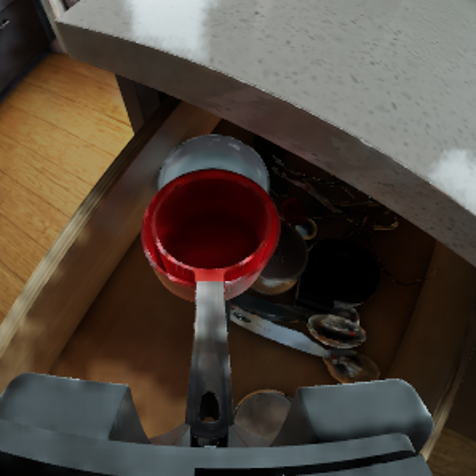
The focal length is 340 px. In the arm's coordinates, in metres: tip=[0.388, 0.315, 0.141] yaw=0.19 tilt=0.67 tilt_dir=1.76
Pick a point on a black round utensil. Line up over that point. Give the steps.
Black round utensil: at (341, 270)
Spot straight below the gripper: (209, 398)
Error right in the picture ≈ 0.103 m
Error up in the picture ≈ 0.098 m
Picture right, in the arm's axes = (cos(yaw), sin(yaw)) = (cos(0.19), sin(0.19)) = (0.982, 0.189)
Picture up, in the arm's axes = (-sin(yaw), cos(yaw)) = (-0.189, 0.982)
Move = error right * picture right + error up * picture up = 0.103 * (0.982, 0.189) + 0.098 * (-0.189, 0.982) = (0.083, 0.116) m
Target = tip + move = (0.388, 0.315) + (0.083, 0.116) = (0.471, 0.431) m
Distance to move = sqrt(0.083^2 + 0.116^2) = 0.143 m
Lined up already (within 0.02 m)? 0.143 >= 0.02, so no
